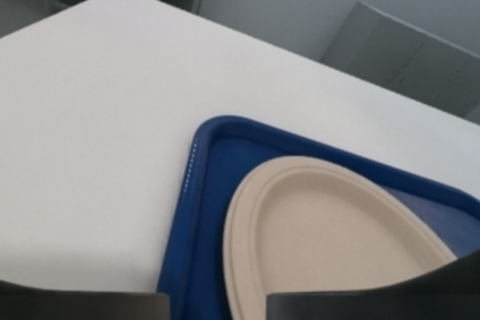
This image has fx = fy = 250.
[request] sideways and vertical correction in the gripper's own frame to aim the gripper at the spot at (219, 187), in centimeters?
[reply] left by 0.2 / down by 1.5
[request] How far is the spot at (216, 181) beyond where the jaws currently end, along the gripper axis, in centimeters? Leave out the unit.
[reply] 14.4
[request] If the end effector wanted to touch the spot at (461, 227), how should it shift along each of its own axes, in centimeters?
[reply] right by 28.6 / down by 9.4 / forward by 20.9
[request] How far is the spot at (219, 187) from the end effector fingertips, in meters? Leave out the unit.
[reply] 0.140
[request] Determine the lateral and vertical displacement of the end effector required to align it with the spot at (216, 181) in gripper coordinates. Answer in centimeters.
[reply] left by 0.4 / down by 1.1
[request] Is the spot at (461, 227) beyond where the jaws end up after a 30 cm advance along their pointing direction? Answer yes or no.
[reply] No
